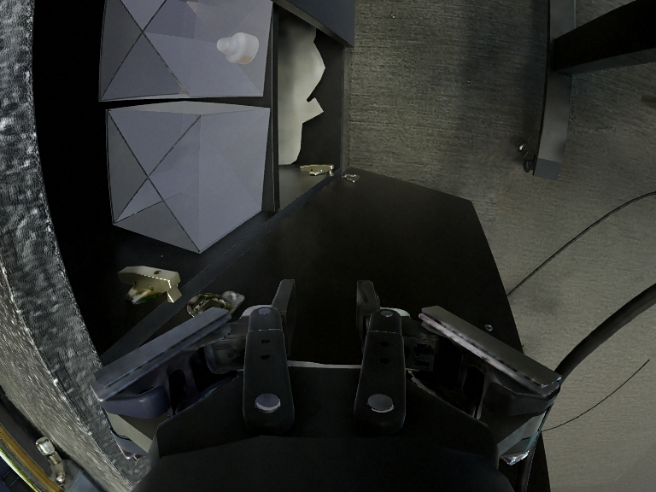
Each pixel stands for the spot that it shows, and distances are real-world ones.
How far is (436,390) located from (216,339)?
0.08 m

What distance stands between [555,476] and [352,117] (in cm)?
196.5

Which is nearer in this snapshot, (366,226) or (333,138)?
(366,226)

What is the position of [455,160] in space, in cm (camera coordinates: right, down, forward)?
(33.6, -22.6, 82.6)

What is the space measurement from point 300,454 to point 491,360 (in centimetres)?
7.8

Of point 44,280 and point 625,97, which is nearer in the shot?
point 44,280

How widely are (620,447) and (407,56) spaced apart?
6.524ft

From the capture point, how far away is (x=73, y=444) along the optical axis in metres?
0.19

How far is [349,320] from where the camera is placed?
0.29 meters

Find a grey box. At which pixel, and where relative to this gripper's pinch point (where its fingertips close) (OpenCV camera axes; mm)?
[178,194], offset (-174, -88, 193)

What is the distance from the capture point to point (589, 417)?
1015 mm

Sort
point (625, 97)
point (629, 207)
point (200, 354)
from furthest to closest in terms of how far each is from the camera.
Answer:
point (629, 207) > point (625, 97) > point (200, 354)

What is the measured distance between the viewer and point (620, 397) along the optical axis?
938 mm

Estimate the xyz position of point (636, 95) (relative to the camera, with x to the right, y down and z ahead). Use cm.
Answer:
(84.9, -41.5, 58.5)

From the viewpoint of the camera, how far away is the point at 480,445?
0.06 metres

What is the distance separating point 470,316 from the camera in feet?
1.07

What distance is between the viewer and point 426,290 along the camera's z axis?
0.36 m

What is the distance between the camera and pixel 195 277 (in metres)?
0.31
